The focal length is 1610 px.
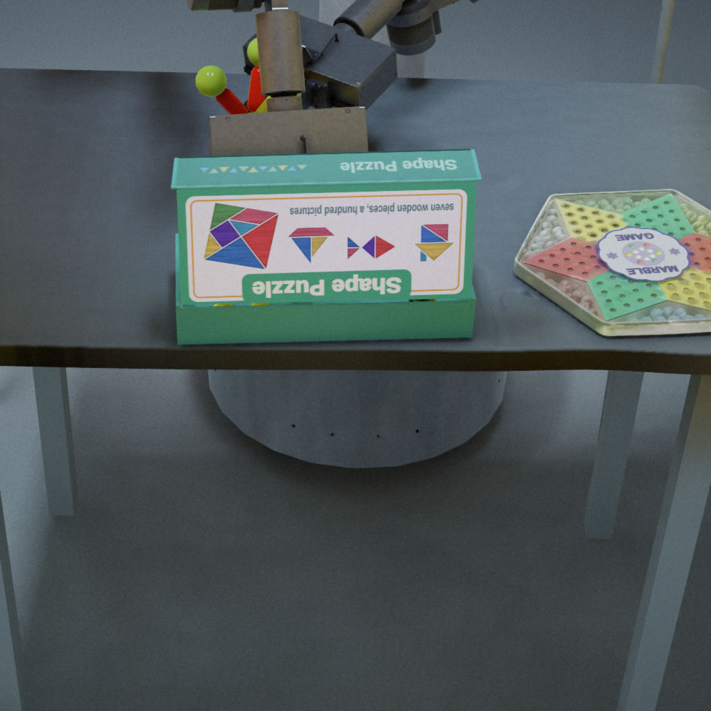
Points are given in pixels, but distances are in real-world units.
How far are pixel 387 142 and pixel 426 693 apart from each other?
789 millimetres

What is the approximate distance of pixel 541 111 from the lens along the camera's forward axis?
81.45 inches

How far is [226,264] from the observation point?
1.616 m

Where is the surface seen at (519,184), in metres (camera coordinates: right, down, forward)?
(0.197, -0.206, 1.932)

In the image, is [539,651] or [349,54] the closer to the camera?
[349,54]

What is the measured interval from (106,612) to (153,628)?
7.7 centimetres

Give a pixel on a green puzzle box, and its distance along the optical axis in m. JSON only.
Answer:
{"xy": [339, 278], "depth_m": 1.636}

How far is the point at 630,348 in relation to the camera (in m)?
1.692

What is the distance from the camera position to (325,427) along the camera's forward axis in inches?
98.07

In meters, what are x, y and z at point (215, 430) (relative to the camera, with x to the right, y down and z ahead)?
(-0.233, 0.125, 2.673)

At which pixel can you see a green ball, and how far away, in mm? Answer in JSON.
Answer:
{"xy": [207, 79], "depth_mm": 1761}

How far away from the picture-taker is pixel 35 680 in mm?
2251

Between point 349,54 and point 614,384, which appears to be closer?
point 349,54

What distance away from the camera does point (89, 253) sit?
5.865 ft

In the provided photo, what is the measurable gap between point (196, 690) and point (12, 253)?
30.06 inches

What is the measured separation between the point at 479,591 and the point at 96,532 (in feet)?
1.954

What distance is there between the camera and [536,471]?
8.615ft

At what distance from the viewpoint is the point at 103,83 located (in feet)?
6.824

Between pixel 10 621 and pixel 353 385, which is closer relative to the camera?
pixel 10 621
